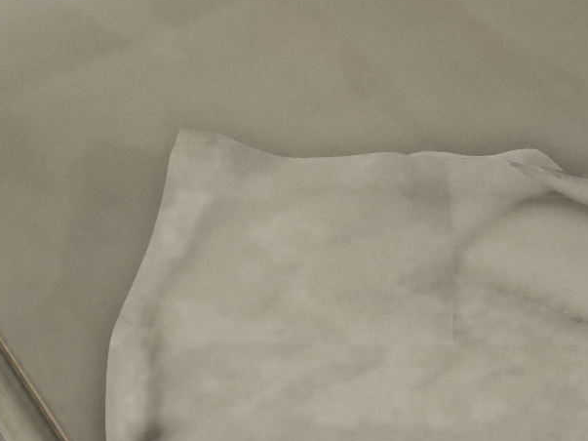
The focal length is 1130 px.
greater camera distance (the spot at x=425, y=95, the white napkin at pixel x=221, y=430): spot at x=425, y=95
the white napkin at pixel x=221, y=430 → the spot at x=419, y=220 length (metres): 0.044
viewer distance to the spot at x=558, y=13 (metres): 0.228
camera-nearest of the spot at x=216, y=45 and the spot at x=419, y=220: spot at x=419, y=220
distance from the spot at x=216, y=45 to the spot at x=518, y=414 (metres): 0.113
